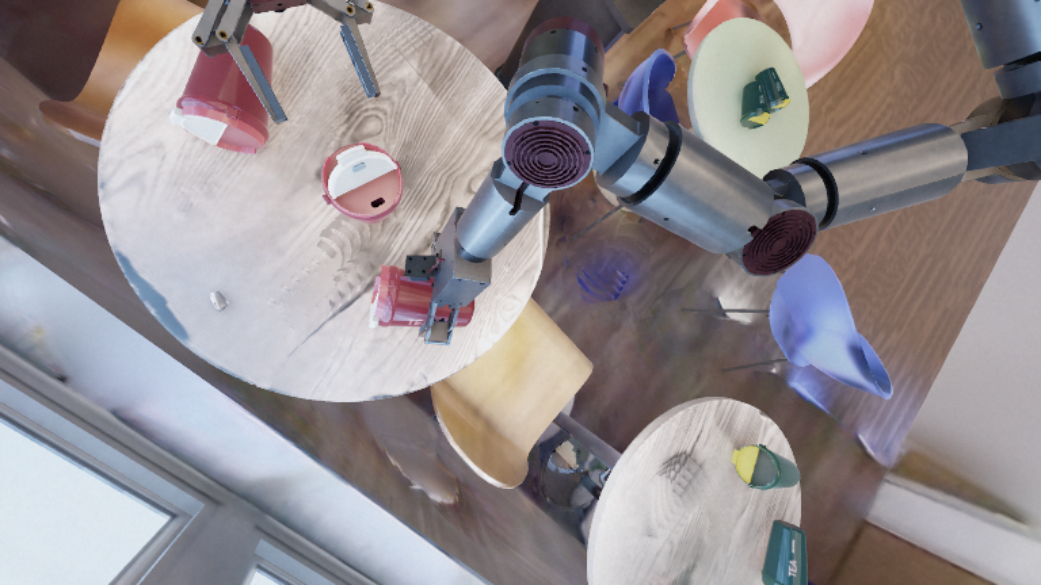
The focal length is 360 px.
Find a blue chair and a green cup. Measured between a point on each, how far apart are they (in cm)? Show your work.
Blue chair: at (813, 290), depth: about 155.1 cm
Green cup: at (752, 106), depth: about 122.4 cm
Gap in the image plane: about 78.3 cm
Depth gap = 155.1 - 122.4 = 32.7 cm
Straight-line distance = sqrt(gap in the image plane^2 + depth gap^2) = sqrt(78.3^2 + 32.7^2) = 84.9 cm
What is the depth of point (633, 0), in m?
0.547
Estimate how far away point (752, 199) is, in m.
0.287
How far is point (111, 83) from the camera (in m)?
0.759
